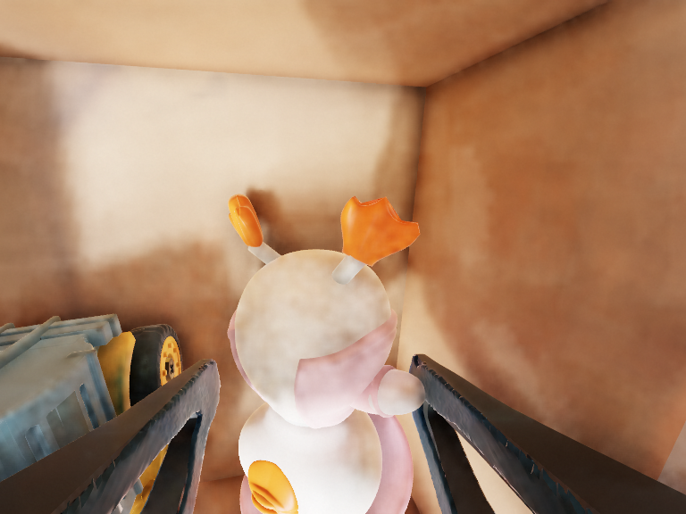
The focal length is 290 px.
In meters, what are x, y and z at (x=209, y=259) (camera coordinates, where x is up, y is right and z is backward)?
(-0.001, -0.053, -0.107)

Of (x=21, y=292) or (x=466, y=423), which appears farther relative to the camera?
(x=21, y=292)

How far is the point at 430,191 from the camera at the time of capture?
117 mm

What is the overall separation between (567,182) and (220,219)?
3.97 inches

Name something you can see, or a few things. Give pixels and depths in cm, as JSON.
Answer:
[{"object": "white duck toy", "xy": [310, 352], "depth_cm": 7.3}]

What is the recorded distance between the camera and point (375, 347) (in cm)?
8.1

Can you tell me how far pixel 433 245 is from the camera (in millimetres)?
117

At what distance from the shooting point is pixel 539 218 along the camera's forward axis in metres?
0.077

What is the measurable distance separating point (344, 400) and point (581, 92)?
9.0cm

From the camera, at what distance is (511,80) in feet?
0.268

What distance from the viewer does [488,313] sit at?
9.3 cm

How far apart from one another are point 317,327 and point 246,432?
0.061 m

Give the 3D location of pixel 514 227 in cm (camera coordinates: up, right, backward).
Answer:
(0.8, 4.4, -8.3)

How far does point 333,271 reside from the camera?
0.081 m

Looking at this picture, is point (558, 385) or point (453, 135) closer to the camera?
point (558, 385)

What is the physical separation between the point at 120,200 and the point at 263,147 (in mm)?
53

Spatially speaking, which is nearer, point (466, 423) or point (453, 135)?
point (466, 423)

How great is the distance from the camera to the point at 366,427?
10.5cm
